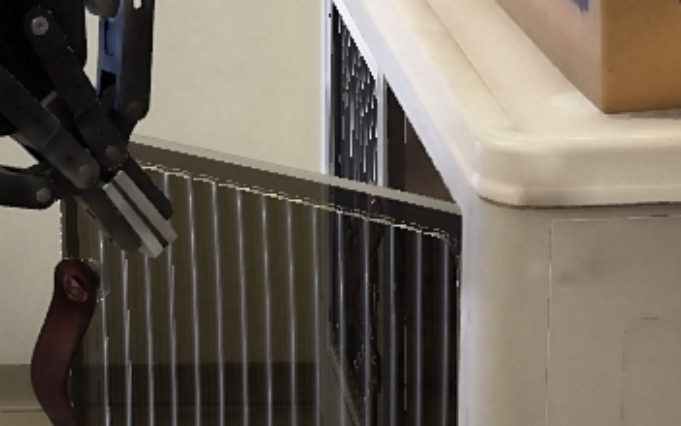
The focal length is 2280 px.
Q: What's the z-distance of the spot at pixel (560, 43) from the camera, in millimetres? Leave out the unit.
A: 845
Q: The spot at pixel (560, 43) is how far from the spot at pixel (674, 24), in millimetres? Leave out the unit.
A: 63
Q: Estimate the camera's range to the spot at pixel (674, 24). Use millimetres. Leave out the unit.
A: 792
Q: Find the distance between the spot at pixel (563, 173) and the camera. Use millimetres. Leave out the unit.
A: 734
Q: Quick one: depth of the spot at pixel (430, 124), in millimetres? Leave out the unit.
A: 840
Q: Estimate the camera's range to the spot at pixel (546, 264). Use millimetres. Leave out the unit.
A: 746
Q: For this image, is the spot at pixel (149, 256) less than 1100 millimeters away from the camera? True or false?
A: True
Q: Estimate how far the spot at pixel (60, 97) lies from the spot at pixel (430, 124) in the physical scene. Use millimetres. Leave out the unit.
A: 136
